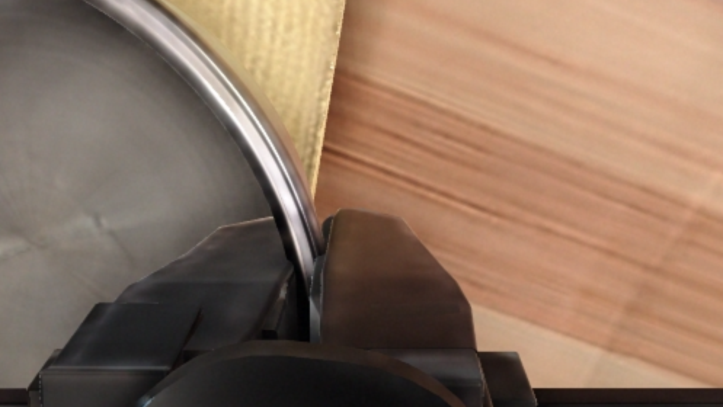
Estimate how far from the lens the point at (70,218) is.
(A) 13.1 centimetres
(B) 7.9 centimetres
(A)
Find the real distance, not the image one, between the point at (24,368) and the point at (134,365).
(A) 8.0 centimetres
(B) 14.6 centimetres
(A)
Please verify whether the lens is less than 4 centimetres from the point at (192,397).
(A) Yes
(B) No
(B)
